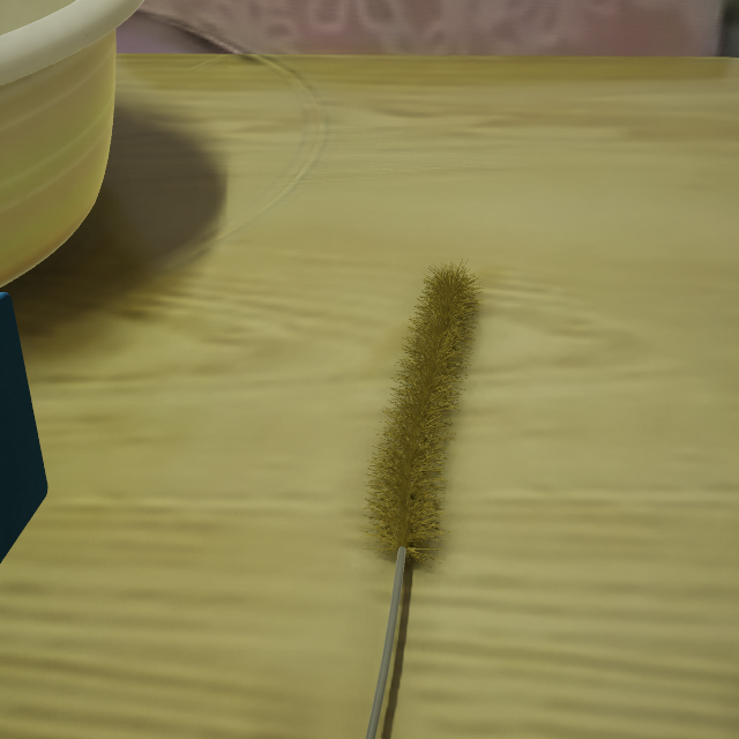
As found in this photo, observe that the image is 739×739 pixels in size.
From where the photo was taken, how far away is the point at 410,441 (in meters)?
0.20

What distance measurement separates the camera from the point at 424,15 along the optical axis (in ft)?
1.39

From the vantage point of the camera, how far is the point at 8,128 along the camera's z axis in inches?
9.04

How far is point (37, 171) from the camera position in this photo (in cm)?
24.7

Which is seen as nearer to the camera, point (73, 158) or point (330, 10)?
point (73, 158)

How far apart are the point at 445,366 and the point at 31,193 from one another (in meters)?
0.13

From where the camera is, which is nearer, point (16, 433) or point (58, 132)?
point (16, 433)

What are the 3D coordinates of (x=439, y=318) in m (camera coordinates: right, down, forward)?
(0.019, -0.014, 0.238)

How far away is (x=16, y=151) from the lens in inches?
9.28

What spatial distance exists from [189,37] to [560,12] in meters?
0.19

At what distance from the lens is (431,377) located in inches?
8.64

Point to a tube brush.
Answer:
[401, 521]

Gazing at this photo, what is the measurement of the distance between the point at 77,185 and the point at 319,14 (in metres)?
0.21

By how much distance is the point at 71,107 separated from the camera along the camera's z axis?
0.25 meters

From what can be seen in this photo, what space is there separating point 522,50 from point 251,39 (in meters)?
0.14

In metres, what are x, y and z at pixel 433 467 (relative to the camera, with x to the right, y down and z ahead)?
(0.015, 0.023, 0.202)

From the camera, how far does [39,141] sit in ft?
0.80

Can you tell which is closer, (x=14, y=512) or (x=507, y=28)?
(x=14, y=512)
